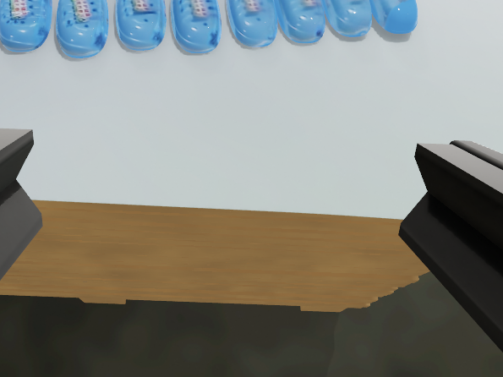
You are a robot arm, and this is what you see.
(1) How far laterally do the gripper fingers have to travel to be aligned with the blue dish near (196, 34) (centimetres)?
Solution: About 1.4cm left, I think.
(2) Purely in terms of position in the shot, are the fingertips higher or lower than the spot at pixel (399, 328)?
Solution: In the shot, the fingertips appear higher than the spot at pixel (399, 328).
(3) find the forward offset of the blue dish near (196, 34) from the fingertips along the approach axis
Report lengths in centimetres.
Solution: I'd say 42.9cm.
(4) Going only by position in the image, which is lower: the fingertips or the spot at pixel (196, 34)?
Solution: In the image, the fingertips appear lower than the spot at pixel (196, 34).
